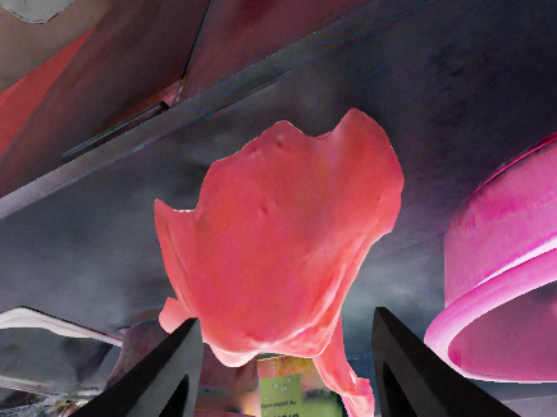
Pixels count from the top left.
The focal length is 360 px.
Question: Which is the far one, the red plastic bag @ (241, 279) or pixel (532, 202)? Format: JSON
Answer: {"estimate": "pixel (532, 202)"}

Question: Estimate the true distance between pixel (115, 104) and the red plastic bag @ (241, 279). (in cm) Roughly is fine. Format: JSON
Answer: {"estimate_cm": 33}

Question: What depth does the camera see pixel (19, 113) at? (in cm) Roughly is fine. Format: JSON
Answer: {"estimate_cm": 81}

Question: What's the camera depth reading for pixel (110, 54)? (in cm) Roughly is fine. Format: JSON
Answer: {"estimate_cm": 58}

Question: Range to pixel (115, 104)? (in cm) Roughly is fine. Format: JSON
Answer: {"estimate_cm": 42}

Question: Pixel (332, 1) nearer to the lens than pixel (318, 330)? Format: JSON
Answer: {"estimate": false}

